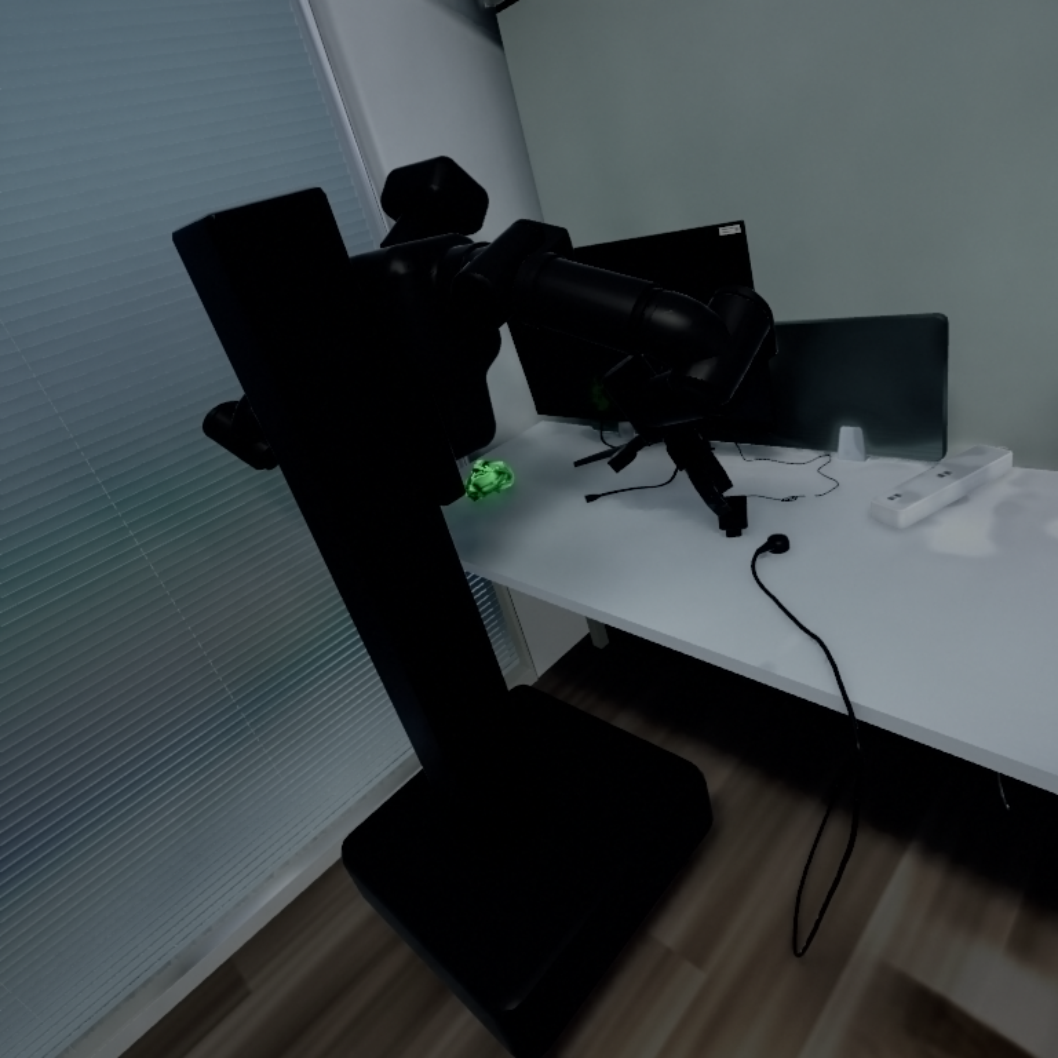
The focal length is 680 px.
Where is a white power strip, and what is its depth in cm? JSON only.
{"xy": [922, 495], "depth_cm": 104.9}
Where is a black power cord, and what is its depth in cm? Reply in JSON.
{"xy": [861, 769], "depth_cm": 74.9}
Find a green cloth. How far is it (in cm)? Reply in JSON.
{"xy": [484, 473], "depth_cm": 153.2}
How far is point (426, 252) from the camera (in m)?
0.930
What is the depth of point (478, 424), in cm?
107.7
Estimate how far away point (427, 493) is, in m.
1.051
